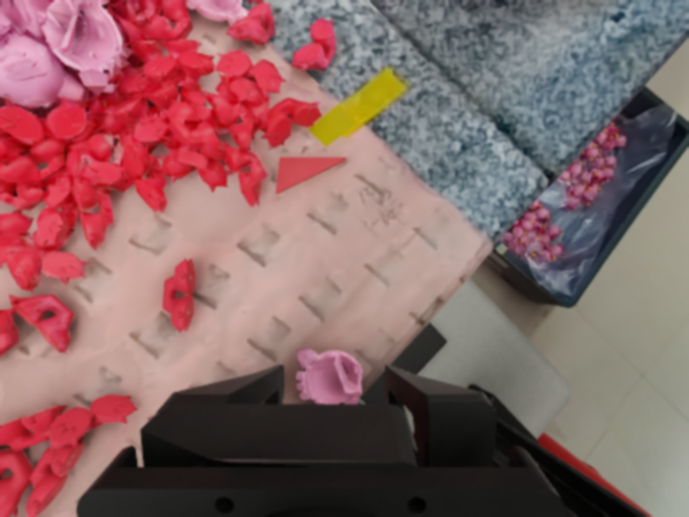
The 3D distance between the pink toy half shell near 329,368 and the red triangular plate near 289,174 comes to 10.2 centimetres.
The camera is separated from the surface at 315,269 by 18.8 centimetres.
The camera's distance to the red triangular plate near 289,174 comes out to 18.9 centimetres.
